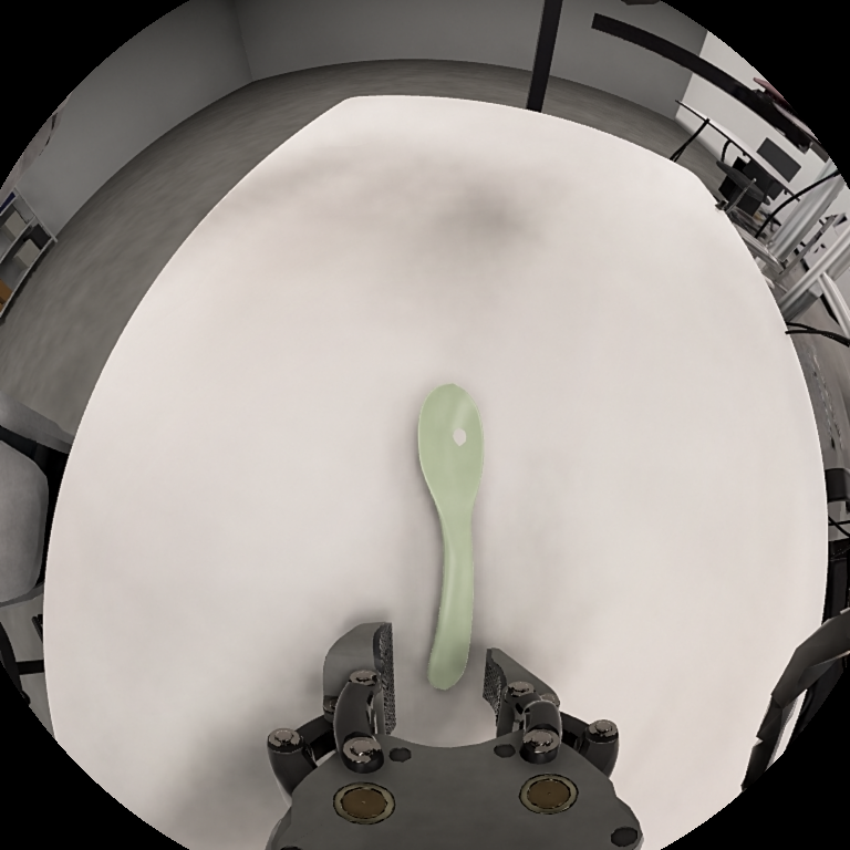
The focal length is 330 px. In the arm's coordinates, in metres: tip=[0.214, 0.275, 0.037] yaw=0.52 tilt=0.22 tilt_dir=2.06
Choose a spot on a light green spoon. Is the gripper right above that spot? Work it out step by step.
Light green spoon: at (463, 475)
Spot straight below the gripper: (437, 655)
Gap right in the picture ≈ 0.013 m
Gap up in the picture ≈ 0.093 m
Picture right, in the arm's axes = (cos(yaw), sin(yaw)) = (cos(0.52), sin(0.52)) = (0.868, 0.497)
Picture up, in the arm's axes = (-sin(yaw), cos(yaw)) = (-0.497, 0.868)
Move = gap right × picture right + gap up × picture up = 0.013 × (0.868, 0.497) + 0.093 × (-0.497, 0.868) = (-0.035, 0.087) m
Target = tip + move = (0.214, 0.275) + (-0.035, 0.087) = (0.179, 0.362) m
Length of the move = √((-0.035)² + 0.087²) = 0.094 m
Lined up (within 0.02 m)? 0.094 ≥ 0.02, so no
